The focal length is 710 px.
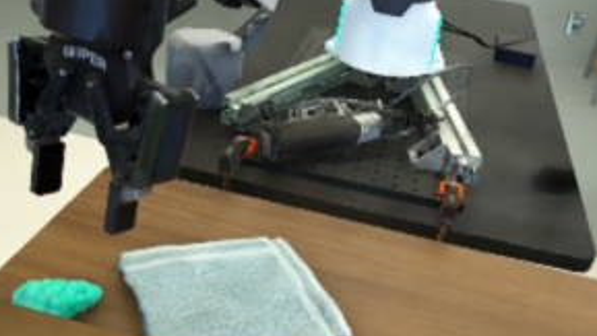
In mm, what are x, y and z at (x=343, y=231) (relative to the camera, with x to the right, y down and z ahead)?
(51, 73, 799)

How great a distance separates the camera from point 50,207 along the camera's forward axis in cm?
199.4

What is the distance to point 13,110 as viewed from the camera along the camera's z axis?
47.8cm

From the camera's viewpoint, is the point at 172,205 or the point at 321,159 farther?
the point at 321,159

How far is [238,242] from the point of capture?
72.9cm

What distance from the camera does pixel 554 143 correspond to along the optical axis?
3.559 feet

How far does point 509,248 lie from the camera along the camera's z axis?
0.818 metres

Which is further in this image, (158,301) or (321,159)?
(321,159)

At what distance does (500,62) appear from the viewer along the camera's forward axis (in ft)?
4.613

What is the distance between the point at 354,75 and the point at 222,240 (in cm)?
50.1

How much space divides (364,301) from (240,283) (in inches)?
4.92

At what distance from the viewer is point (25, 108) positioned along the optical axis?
19.04 inches

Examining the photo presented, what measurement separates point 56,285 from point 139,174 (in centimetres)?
22.7

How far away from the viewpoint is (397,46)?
3.378 ft

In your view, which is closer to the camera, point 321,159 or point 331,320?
point 331,320

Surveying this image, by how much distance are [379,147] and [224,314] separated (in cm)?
41.6

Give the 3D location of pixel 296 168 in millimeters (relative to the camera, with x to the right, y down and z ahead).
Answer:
(-3, 1, 881)

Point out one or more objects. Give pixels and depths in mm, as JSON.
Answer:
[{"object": "light blue cloth", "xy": [281, 308], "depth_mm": 643}]
